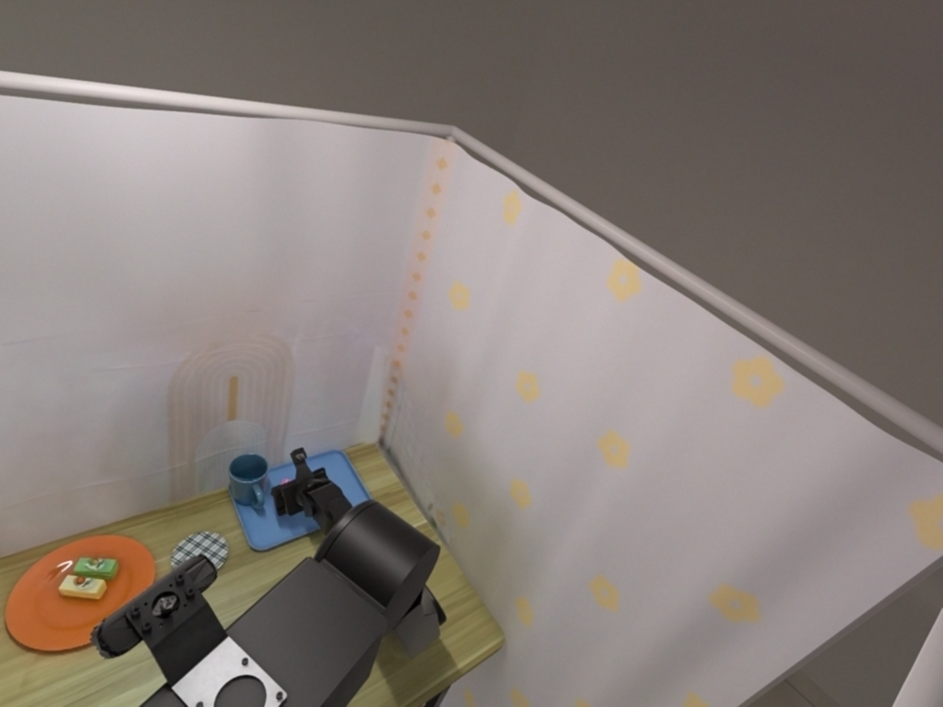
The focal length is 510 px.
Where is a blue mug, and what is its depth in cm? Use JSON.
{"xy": [249, 469], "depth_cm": 122.0}
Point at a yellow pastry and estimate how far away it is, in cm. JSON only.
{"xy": [95, 589], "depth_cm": 95.4}
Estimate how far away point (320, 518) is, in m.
1.045
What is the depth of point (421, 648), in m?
0.885
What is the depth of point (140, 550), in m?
1.046
